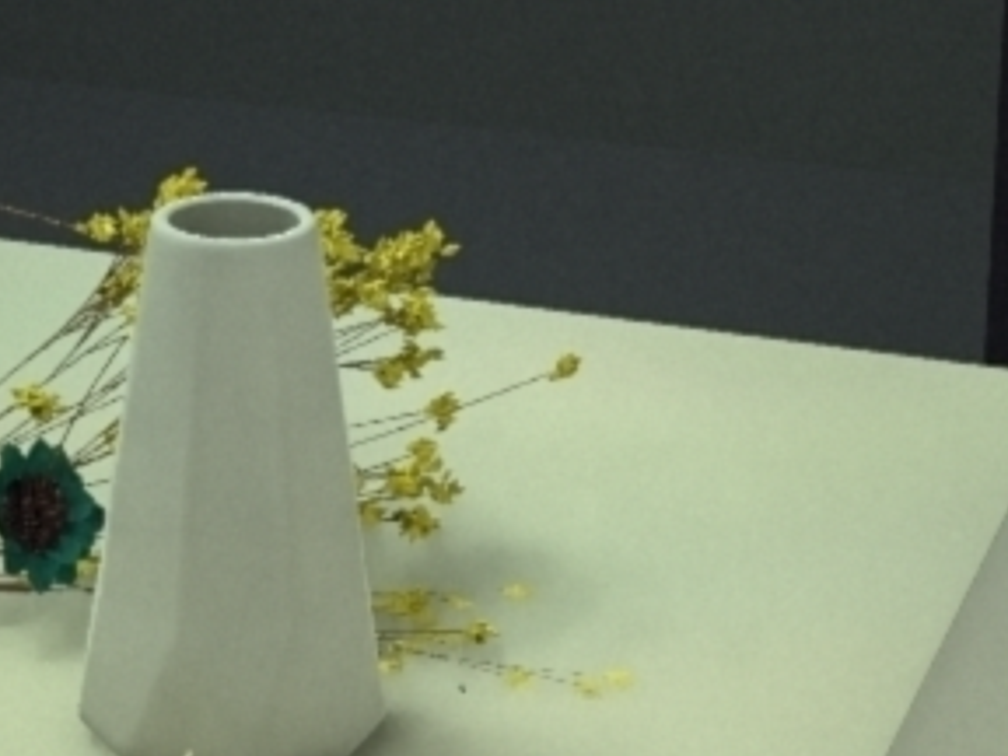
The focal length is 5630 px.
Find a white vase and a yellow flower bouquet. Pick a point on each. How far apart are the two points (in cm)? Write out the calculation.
White vase: pixel (253, 656), depth ~ 138.7 cm
Yellow flower bouquet: pixel (15, 502), depth ~ 147.4 cm
Gap in the image plane ~ 7.8 cm
Depth gap = 147.4 - 138.7 = 8.7 cm
Distance = sqrt(gap in the image plane**2 + depth gap**2) = sqrt(7.8**2 + 8.7**2) = 11.7 cm
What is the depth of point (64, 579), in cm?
148.6
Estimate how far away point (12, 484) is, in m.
1.478
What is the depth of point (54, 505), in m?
1.479
